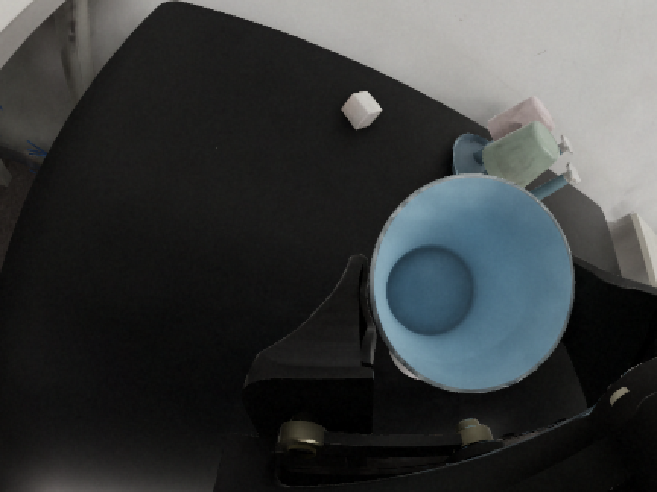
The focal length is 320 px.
The green cup at pixel 533,145 lies at a distance from the white block at pixel 362,117 of about eight inches.
In camera coordinates, the white block has a depth of fourteen inches.
Of the blue cup at pixel 491,321 and the green cup at pixel 533,145, the camera is closer to the blue cup.
